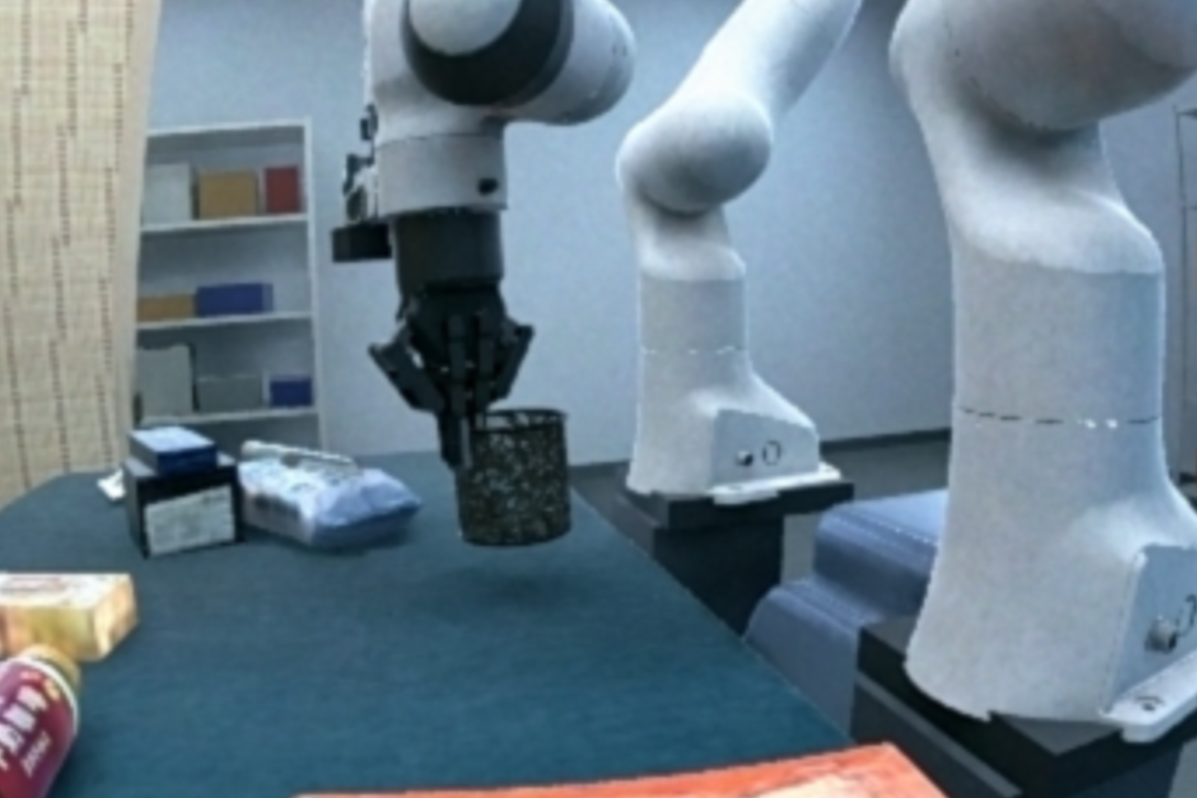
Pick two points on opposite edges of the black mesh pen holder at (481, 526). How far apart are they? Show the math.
Physical span ≈ 7.8 cm
Edges: (455, 477), (567, 477)
Apparent span = 567 − 455 = 112 px
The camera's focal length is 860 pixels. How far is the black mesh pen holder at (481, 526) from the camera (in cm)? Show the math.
Depth = focal length × physical span ÷ apparent span = 860 × 7.8 ÷ 112 = 59.9 cm
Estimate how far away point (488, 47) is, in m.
0.406
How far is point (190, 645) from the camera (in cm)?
54.2
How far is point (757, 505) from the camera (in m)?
0.798
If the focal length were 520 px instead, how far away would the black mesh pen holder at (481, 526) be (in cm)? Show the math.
Depth = focal length × physical span ÷ apparent span = 520 × 7.8 ÷ 112 = 36.2 cm
